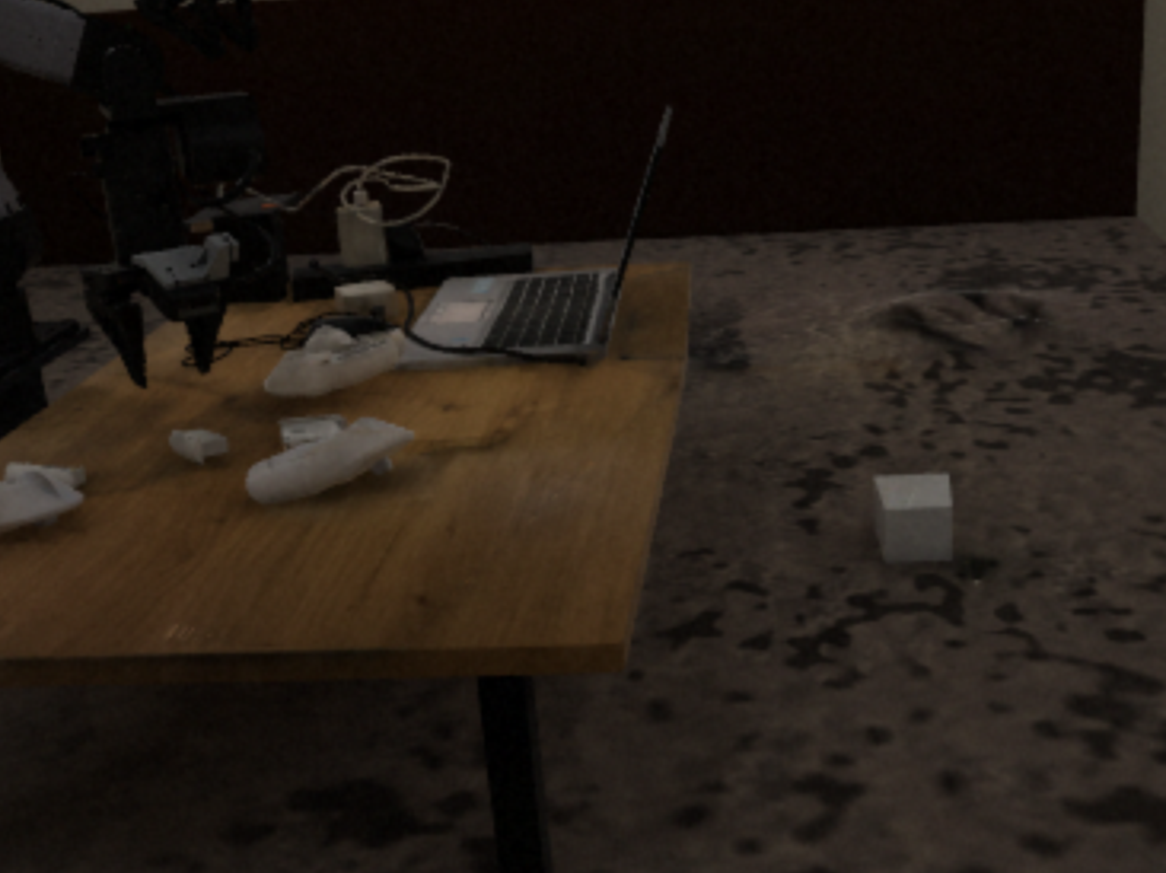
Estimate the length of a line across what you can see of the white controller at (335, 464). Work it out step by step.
True span ≈ 12.4 cm
Opposite edges: (258, 503), (404, 430)
Span in the image = sqrt((404 - 258)^2 + (503 - 430)^2) = 163 px
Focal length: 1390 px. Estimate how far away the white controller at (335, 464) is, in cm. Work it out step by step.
Depth = focal length * true span / span in the image = 1390 * 12.4 / 163 = 105.7 cm
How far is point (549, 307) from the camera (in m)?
1.495
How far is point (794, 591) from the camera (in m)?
1.303
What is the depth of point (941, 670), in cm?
115.0
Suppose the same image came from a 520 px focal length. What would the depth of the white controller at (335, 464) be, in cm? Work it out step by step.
Depth = focal length * true span / span in the image = 520 * 12.4 / 163 = 39.6 cm
